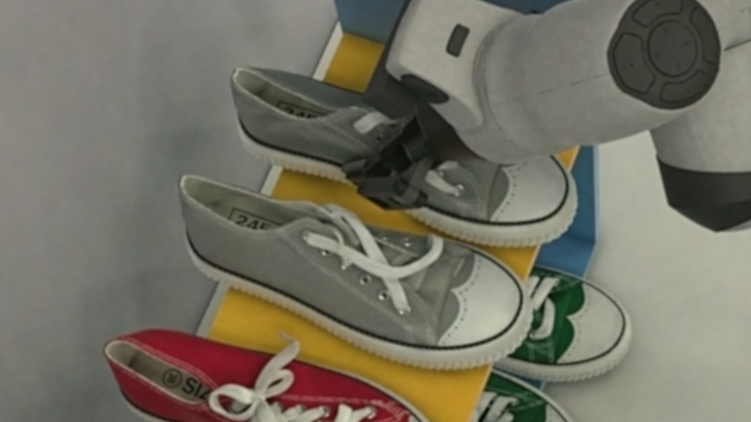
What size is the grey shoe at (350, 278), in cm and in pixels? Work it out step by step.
Real span ≈ 24.9 cm
Edge pixels: (184, 228), (526, 331)
Apparent span = sqrt((526 - 184)^2 + (331 - 228)^2) = 357 px
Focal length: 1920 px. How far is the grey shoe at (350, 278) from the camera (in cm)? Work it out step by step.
Depth = focal length * real span / apparent span = 1920 * 24.9 / 357 = 133.9 cm
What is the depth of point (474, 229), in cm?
135.3
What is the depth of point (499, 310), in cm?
130.9
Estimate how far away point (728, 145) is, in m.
1.163
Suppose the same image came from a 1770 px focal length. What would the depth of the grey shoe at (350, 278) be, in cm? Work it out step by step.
Depth = focal length * real span / apparent span = 1770 * 24.9 / 357 = 123.5 cm
